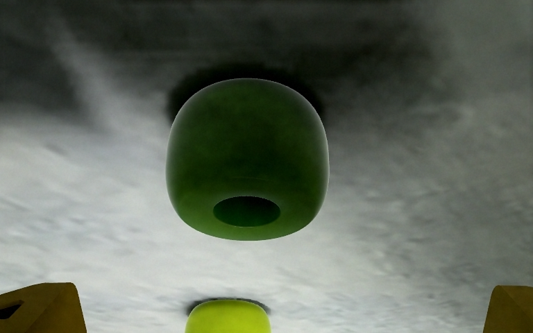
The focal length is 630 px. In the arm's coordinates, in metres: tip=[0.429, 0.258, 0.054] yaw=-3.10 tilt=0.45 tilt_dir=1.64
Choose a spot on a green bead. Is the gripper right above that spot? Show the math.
Green bead: pixel (275, 152)
Going straight down, the gripper lands at: (282, 203)
Error right in the picture ~ -0.001 m
Error up in the picture ~ 0.009 m
Picture right, in the arm's axes = (cos(yaw), sin(yaw)) = (cos(-3.10), sin(-3.10)) = (-0.999, -0.042)
Picture up, in the arm's axes = (-sin(yaw), cos(yaw)) = (0.042, -0.999)
Move = error right * picture right + error up * picture up = -0.001 * (-0.999, -0.042) + 0.009 * (0.042, -0.999) = (0.001, -0.009) m
Goal = tip + move = (0.429, 0.258) + (0.001, -0.009) = (0.430, 0.249) m
Distance to move = sqrt(0.001**2 + (-0.009)**2) = 0.009 m
Lined up (within 0.02 m)? 0.009 < 0.02, so yes
